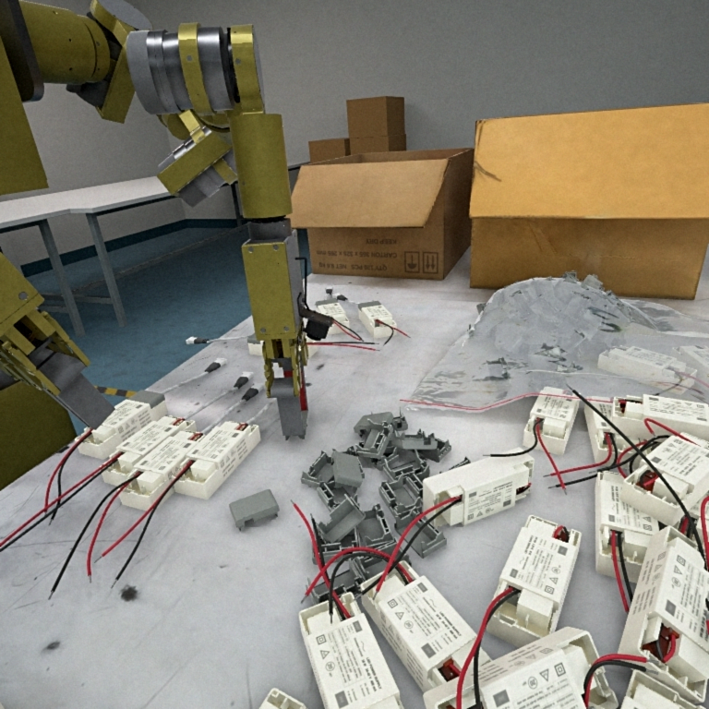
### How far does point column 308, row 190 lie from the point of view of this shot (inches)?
approximately 40.3 in

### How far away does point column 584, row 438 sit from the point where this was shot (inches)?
approximately 20.2 in

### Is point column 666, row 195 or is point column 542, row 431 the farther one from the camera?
point column 666, row 195

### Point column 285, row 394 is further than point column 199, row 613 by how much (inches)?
approximately 5.0 in

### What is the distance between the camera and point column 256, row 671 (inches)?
approximately 12.4 in

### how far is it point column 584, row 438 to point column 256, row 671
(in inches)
approximately 15.2 in

